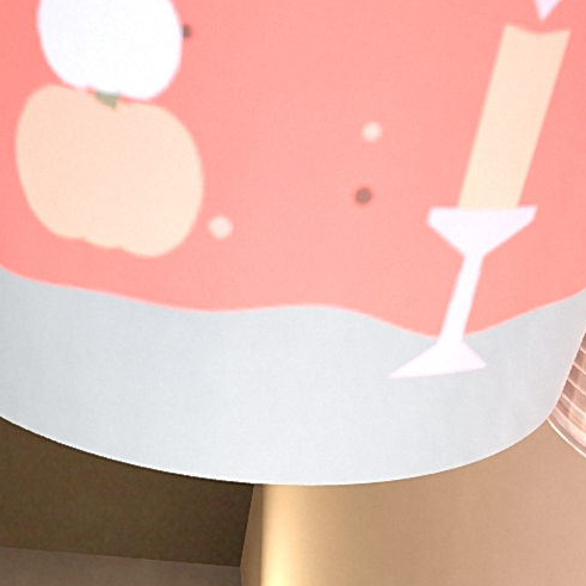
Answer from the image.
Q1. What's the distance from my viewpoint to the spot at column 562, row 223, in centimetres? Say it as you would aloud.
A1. Fourteen centimetres.

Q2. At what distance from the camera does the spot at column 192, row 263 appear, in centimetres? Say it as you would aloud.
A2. Thirteen centimetres.

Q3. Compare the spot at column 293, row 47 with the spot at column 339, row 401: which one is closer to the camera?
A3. The spot at column 293, row 47.

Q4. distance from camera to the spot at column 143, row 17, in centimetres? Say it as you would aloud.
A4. Twelve centimetres.

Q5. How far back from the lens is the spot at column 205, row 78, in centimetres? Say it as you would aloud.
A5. Twelve centimetres.

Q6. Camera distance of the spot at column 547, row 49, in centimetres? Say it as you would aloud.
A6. Thirteen centimetres.

